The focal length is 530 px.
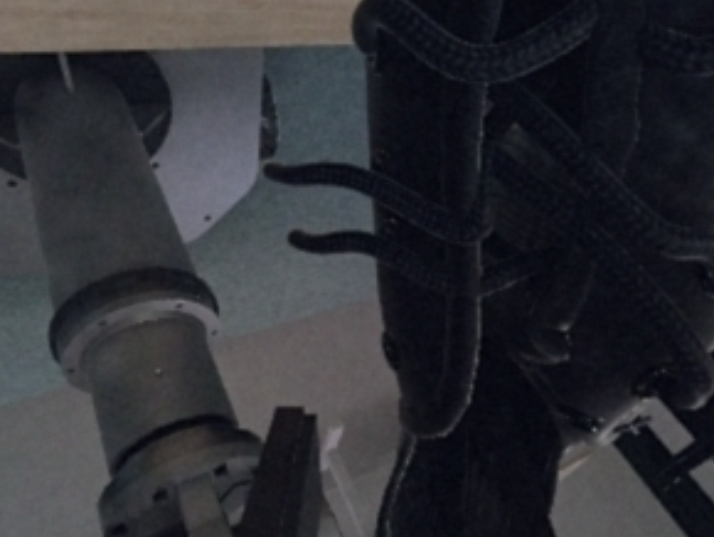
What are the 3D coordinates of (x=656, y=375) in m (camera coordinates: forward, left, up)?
(0.073, -0.043, -0.015)

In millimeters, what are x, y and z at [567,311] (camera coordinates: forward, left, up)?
(69, -28, -6)

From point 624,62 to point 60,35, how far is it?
411 millimetres

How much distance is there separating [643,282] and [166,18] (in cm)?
41.4

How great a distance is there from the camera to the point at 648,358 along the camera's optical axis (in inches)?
2.88

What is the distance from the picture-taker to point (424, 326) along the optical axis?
0.084 meters

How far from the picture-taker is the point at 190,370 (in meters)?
0.429

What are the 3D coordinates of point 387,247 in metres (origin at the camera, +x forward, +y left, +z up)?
(0.078, -0.005, 0.003)

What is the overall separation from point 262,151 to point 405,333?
1034 millimetres

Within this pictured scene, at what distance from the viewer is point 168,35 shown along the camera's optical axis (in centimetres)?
39.8

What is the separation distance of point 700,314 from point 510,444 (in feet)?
0.162

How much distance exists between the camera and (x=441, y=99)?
0.064m

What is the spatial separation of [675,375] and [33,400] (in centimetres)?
184.6

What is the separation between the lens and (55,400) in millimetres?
1632

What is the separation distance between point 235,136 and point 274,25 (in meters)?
0.452

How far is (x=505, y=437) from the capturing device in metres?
0.108

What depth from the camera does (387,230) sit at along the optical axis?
85 mm

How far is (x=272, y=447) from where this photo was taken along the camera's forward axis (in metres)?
0.108
